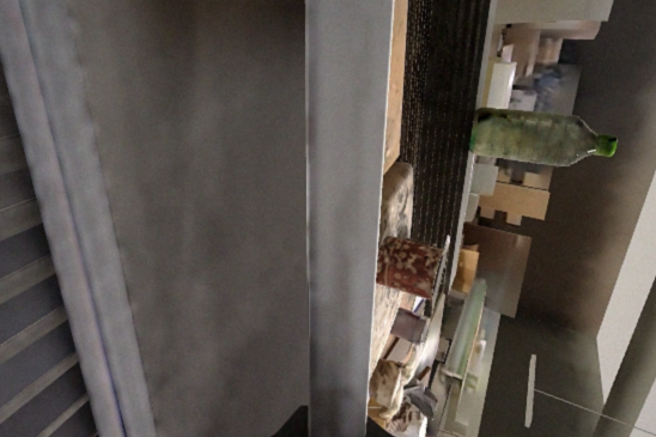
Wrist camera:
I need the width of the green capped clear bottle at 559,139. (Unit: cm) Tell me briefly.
Close to 7.8 centimeters.
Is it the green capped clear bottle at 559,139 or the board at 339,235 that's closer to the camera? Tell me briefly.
The closer one is the board.
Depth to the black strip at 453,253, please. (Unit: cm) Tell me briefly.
Somewhere near 79.4 centimeters.
